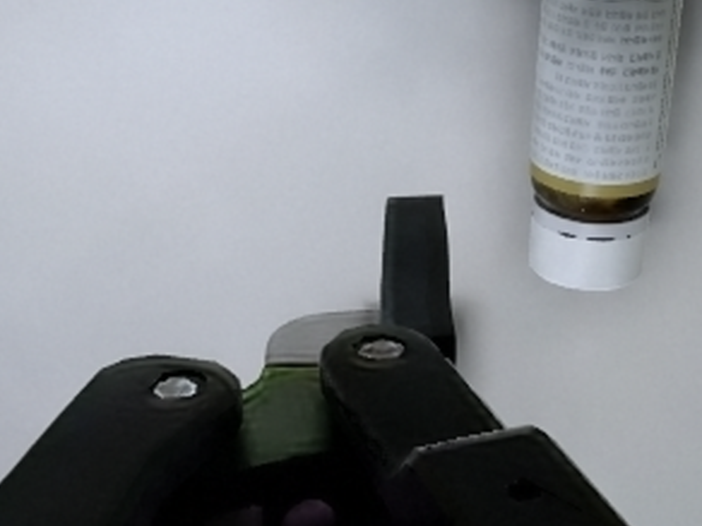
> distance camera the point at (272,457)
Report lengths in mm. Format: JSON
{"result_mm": 121}
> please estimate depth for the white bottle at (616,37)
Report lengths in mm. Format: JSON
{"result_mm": 219}
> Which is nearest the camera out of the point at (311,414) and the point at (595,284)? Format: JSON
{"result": "point at (311,414)"}
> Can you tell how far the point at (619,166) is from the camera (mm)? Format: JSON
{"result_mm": 230}
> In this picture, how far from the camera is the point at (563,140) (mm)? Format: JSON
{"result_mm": 230}
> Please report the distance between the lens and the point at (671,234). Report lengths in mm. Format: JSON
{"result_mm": 261}
